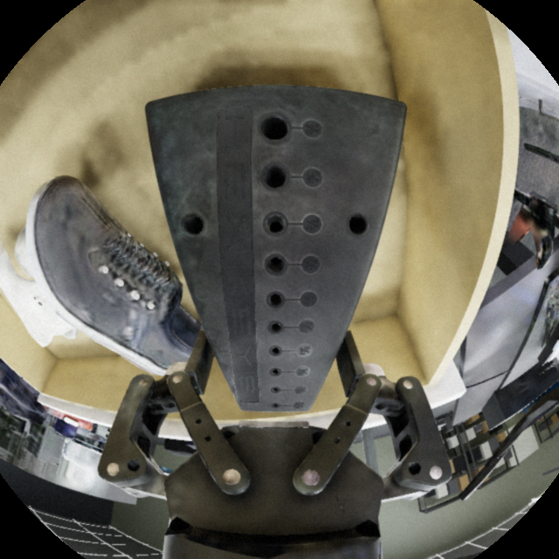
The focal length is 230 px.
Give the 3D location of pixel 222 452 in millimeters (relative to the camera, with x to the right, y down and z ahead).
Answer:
(-21, 62, 66)

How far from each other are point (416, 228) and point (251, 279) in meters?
0.143

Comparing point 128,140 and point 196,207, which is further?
point 128,140

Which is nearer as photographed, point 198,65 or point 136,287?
point 198,65

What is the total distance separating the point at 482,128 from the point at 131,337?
27.0 cm

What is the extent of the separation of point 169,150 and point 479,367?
1.738 feet

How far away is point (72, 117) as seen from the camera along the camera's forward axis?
0.349ft

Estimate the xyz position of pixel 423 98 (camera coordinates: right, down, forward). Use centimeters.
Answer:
(8.7, -11.0, 9.3)

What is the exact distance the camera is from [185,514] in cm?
4.6

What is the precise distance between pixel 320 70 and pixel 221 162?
103 millimetres

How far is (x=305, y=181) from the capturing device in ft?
0.316

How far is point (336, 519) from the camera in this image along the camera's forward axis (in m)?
0.047

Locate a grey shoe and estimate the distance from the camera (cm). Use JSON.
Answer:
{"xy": [71, 218], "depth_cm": 11.5}

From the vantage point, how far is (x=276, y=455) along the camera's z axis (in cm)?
7.2

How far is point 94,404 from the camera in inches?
9.47

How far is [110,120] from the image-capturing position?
0.118 meters

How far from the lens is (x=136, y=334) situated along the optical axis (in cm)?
16.9

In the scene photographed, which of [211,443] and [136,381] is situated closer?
[211,443]
